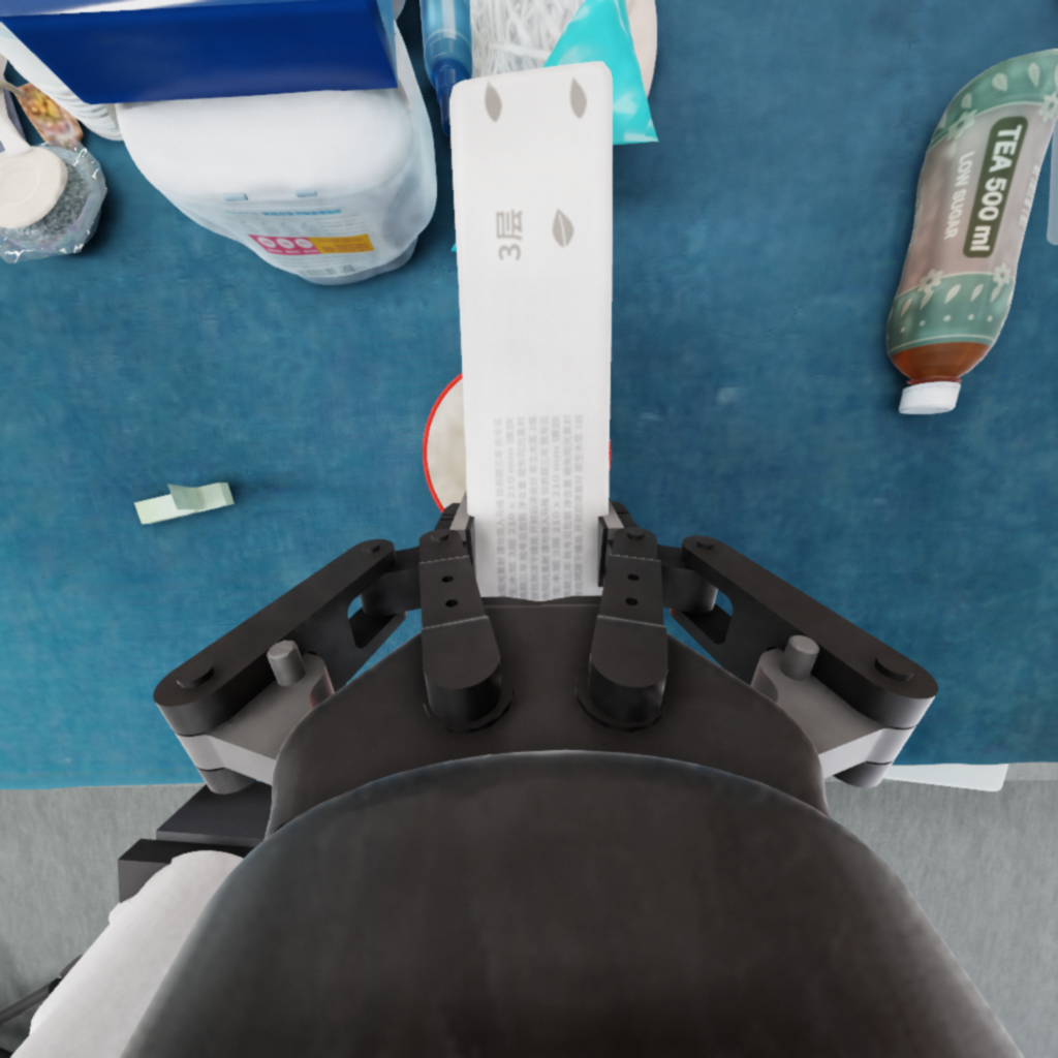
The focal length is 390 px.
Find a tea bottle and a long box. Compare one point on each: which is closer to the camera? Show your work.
Tea bottle: at (965, 272), depth ~ 27.4 cm
Long box: at (549, 117), depth ~ 11.4 cm
Comparison: 11.4 < 27.4
Answer: long box
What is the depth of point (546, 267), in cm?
11.9
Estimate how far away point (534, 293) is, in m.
0.12
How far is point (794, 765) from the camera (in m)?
0.06
